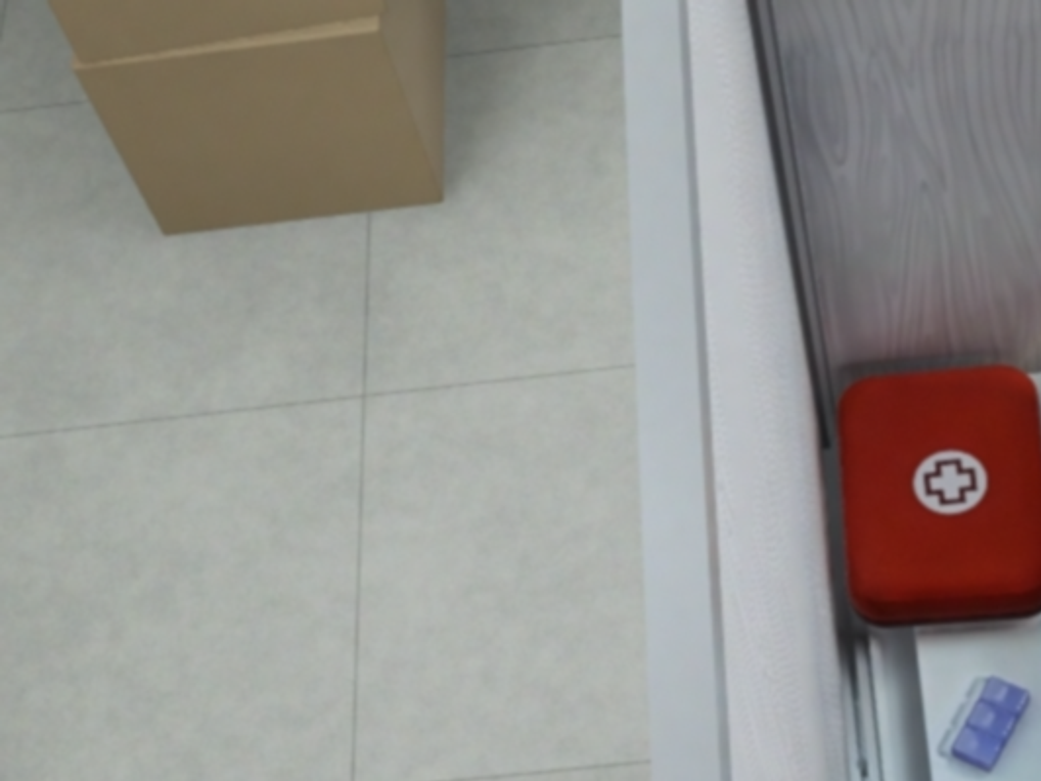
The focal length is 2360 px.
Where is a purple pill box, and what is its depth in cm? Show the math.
Location: (998, 717)
Endpoints: (968, 765), (1012, 683)
Span in pixels = sqrt((1012 - 968)**2 + (765 - 683)**2) = 93 px
True span ~ 8.5 cm
Depth = focal length * true span / span in pixels = 2360 * 8.5 / 93 = 215.7 cm
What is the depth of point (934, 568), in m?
2.131
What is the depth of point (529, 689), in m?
3.033
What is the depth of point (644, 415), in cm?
89.7
